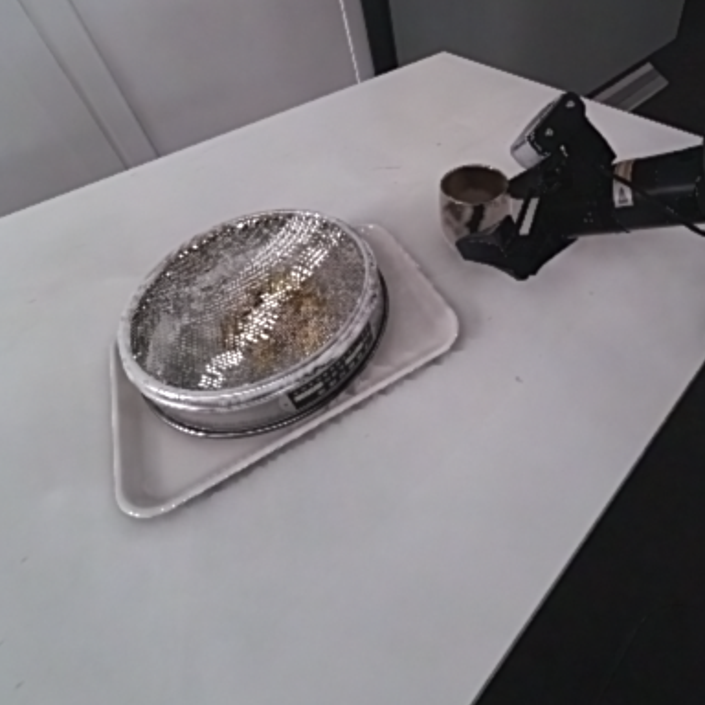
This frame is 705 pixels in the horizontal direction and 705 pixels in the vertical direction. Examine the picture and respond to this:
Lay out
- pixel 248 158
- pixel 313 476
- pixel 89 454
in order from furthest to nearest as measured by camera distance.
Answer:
pixel 248 158
pixel 89 454
pixel 313 476

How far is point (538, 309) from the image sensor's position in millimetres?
383

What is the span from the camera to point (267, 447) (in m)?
0.370

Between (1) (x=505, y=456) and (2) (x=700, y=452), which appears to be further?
(2) (x=700, y=452)

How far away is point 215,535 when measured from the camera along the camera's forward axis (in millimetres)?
361

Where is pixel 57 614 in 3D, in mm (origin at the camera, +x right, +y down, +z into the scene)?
(-150, 129, 364)

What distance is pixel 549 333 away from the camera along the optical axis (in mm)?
367

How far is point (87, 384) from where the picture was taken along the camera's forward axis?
18.20 inches

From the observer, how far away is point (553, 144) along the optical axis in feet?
0.865

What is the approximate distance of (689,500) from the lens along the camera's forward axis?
36.12 inches

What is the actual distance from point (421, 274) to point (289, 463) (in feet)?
0.607

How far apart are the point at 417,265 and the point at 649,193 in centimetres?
22.7

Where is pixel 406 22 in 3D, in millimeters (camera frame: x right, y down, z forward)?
(147, -1004, 1151)

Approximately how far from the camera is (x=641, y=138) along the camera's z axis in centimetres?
48.3

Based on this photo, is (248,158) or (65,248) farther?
(248,158)

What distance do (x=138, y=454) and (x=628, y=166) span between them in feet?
1.355

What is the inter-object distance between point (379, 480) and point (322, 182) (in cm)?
38.0
